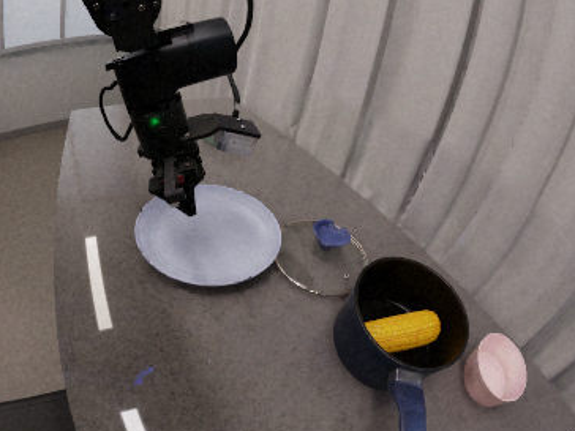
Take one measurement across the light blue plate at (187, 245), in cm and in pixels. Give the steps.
Actual size ≈ 22.4 cm
Opposite edges: (134, 235), (280, 235)
Size in the image = 280 - 134 = 146 px
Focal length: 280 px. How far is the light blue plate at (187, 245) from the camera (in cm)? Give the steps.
Distance = focal length · actual size / size in the image = 280 · 22.4 / 146 = 43.0 cm
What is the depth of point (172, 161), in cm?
27.5
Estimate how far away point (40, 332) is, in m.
0.868
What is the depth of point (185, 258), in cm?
39.0
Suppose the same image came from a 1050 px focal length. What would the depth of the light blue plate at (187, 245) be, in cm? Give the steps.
Distance = focal length · actual size / size in the image = 1050 · 22.4 / 146 = 161.1 cm
